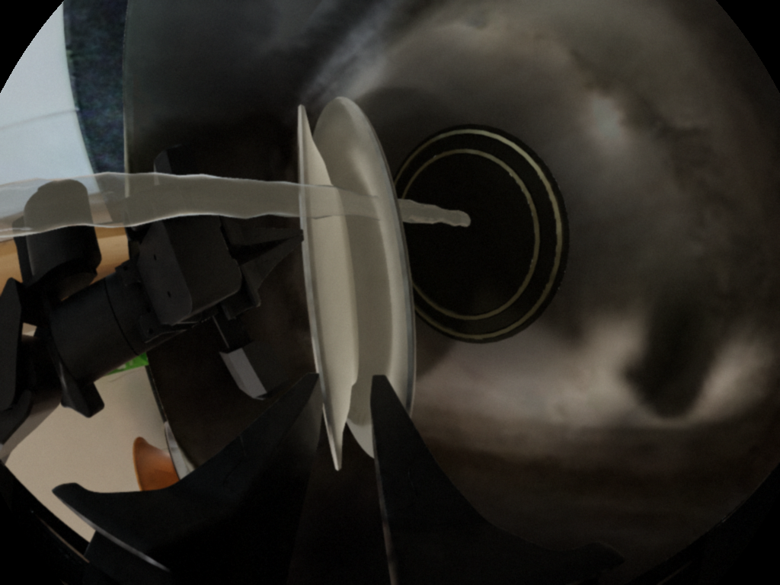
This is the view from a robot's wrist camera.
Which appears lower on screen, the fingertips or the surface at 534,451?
the surface at 534,451
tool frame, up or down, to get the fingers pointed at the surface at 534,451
down
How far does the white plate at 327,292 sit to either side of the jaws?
left: 5 mm
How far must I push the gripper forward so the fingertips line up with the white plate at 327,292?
roughly 8 mm
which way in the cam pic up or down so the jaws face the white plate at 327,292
up
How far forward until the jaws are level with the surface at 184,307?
roughly 30 mm
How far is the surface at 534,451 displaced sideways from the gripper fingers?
right: 89 mm
